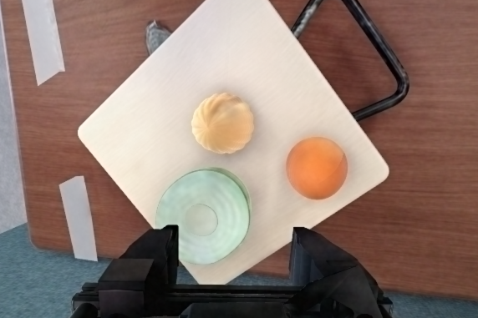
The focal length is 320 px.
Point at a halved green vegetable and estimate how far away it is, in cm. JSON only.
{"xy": [213, 234], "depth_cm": 18.0}
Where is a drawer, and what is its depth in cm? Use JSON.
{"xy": [389, 103], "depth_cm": 23.4}
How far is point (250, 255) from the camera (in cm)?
21.6
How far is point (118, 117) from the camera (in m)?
0.209
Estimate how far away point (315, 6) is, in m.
0.226
